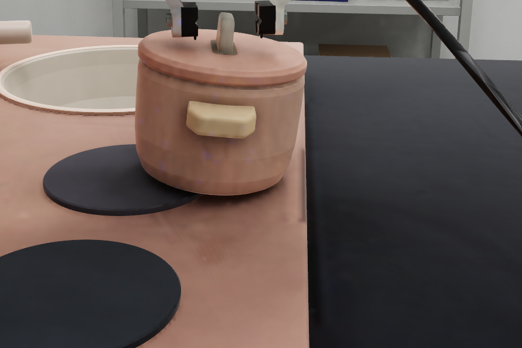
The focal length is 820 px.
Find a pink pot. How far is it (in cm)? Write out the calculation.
Pixel: (233, 144)
Endpoints: (134, 122), (295, 138)
Size in the image = √((295 − 134)² + (138 − 122)²) = 162 px
Physical size ≈ 9.2 cm
Depth = focal length × physical size ÷ size in the image = 820 × 9.2 ÷ 162 = 46.6 cm
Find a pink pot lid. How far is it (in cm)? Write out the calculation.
Pixel: (244, 55)
Endpoints: (141, 40), (304, 58)
Size in the image = √((304 − 141)² + (58 − 40)²) = 164 px
Physical size ≈ 9.5 cm
Depth = focal length × physical size ÷ size in the image = 820 × 9.5 ÷ 164 = 47.5 cm
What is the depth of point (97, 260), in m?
0.386
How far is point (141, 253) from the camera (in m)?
0.394
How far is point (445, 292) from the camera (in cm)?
44.2
